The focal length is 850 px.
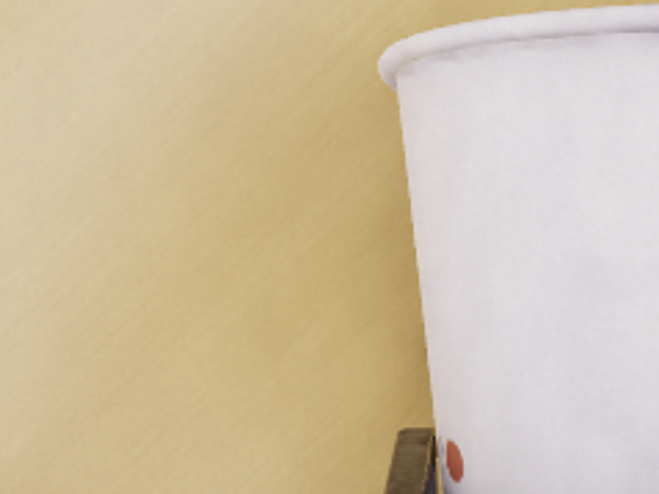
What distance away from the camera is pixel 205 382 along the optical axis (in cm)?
19.0

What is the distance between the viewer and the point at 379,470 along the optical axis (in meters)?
0.182

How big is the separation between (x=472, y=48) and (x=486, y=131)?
0.038 ft

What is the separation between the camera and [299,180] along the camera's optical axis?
0.191 m

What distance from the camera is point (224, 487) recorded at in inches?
7.38

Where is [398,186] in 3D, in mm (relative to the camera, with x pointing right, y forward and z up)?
(16, 188, 13)

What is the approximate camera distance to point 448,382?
133mm

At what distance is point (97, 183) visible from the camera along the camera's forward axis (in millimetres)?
198

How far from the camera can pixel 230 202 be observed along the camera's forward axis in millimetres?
193

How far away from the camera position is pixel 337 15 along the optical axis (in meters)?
0.194

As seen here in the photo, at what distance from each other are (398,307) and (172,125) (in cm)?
6.2

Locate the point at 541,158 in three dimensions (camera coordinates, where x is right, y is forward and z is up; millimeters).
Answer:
(29, 114, 12)

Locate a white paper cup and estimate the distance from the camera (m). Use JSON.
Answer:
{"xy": [613, 244], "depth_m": 0.108}

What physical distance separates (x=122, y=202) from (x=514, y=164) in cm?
10.5
